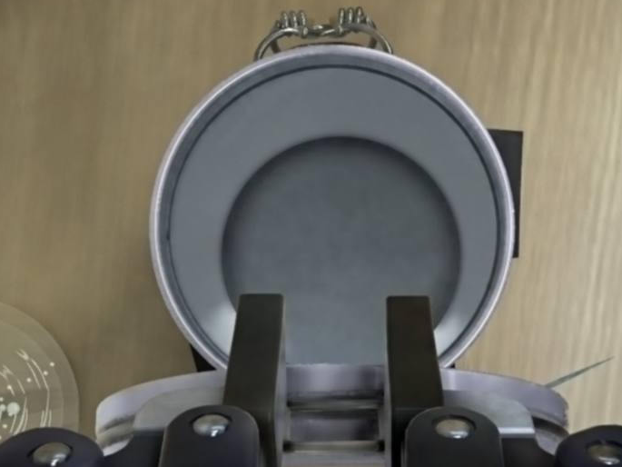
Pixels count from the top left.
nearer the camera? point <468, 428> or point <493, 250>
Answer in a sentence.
Of point <468, 428> and point <493, 250>, nearest the camera position is point <468, 428>.

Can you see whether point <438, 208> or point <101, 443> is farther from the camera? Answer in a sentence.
Out of point <438, 208> and point <101, 443>, the one further from the camera is point <438, 208>.

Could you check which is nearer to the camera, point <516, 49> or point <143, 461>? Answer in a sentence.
Comparing how far point <516, 49> and point <143, 461> are from the camera, the nearer is point <143, 461>.

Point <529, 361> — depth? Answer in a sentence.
From the look of it, point <529, 361> is 17.6 inches from the camera.

